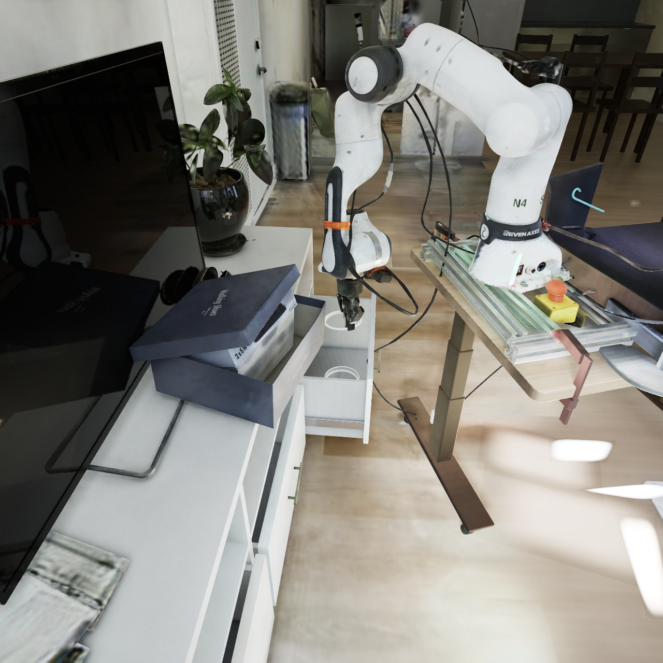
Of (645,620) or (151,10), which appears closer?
(645,620)

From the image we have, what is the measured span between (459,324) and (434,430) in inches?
16.34

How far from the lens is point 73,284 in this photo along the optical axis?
79.5 cm

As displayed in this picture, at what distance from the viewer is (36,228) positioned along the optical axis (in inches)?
27.71

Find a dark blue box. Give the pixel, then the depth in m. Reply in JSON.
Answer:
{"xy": [218, 390], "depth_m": 0.970}

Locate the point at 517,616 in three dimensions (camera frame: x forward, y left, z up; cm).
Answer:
(127.1, -48.2, -74.0)

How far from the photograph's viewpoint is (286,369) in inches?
38.33

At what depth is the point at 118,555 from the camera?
29.96 inches

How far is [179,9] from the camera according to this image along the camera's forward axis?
1.737 meters

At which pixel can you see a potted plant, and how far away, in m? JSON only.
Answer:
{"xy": [222, 196], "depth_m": 1.437}

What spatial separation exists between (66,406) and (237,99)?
974 millimetres

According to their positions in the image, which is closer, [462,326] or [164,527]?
[164,527]

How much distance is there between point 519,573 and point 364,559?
16.97 inches

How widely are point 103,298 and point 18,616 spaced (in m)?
0.499

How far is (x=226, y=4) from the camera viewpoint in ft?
6.241

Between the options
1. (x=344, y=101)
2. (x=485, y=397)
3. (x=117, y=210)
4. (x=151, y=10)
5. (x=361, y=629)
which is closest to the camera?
(x=117, y=210)

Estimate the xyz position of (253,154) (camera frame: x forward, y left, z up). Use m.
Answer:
(1.451, 0.232, 0.525)

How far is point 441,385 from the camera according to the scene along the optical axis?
145.2cm

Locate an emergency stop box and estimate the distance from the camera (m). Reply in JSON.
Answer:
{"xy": [559, 307], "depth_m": 1.026}

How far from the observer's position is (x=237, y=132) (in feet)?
4.805
